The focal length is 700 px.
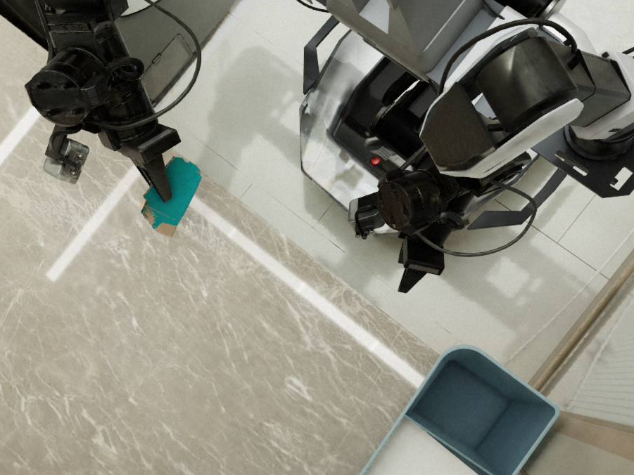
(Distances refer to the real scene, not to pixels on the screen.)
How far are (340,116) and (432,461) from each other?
1.027 m

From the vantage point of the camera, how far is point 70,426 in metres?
0.905

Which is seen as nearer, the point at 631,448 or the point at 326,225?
the point at 631,448

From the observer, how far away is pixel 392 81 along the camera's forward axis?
1.652 meters

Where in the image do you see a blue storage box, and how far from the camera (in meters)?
(478, 419), 0.838 meters

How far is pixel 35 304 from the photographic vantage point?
3.095ft

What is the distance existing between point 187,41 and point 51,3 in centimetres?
122.0

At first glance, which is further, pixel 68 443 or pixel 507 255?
pixel 507 255

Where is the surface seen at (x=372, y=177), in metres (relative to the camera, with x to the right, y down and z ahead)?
(0.121, -0.131, 1.557)

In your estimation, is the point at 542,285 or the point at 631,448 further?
the point at 542,285

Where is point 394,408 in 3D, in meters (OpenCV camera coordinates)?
(0.094, 0.208, 0.856)

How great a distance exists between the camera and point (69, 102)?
644 millimetres

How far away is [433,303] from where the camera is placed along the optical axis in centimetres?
172.7

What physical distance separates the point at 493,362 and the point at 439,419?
19.2 cm

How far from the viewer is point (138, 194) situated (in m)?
0.954

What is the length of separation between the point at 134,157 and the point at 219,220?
0.208 m

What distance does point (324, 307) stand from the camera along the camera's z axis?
891 millimetres

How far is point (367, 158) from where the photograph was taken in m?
1.586
